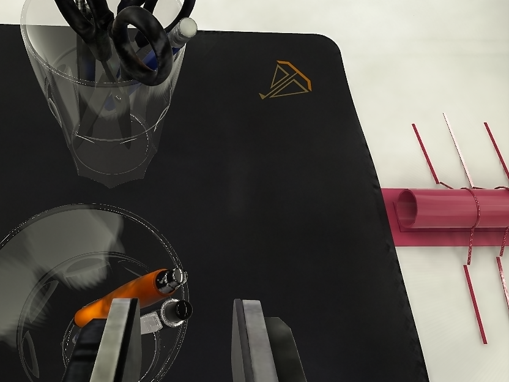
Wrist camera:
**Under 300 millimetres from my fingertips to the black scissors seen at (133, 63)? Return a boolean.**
True

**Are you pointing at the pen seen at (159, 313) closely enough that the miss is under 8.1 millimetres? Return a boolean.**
False

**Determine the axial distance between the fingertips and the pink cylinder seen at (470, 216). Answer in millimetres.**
190

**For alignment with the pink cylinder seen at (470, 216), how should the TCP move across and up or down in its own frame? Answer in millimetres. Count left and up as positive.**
-183, -49

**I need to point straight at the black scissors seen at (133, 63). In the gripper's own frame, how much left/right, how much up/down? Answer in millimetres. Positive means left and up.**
25, 57

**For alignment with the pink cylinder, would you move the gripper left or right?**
right

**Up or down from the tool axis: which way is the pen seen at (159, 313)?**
down

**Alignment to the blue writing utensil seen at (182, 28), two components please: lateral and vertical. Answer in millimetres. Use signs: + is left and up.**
3, 73

